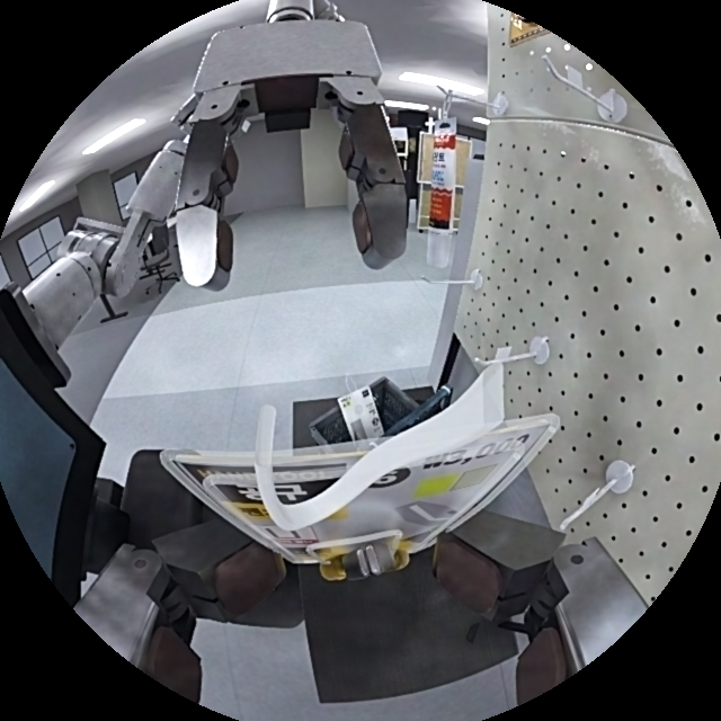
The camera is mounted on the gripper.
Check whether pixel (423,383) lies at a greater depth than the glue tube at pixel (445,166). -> Yes.
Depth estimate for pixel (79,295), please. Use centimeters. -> Approx. 22.0 cm.
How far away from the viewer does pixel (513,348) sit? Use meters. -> Approx. 0.319 m.
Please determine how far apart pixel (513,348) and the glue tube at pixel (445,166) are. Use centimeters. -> Approx. 25.3 cm.
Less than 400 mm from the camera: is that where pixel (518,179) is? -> Yes.
